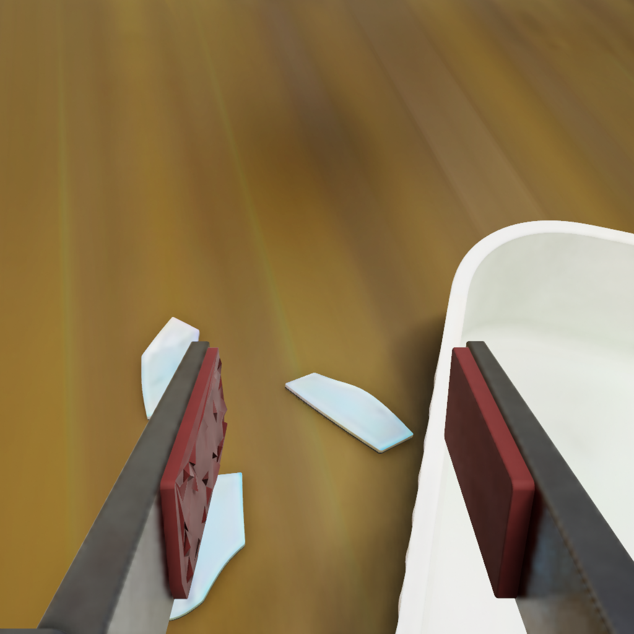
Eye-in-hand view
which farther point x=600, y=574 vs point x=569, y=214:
Point x=569, y=214
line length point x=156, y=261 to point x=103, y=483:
12 centimeters
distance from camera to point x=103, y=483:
24 centimeters
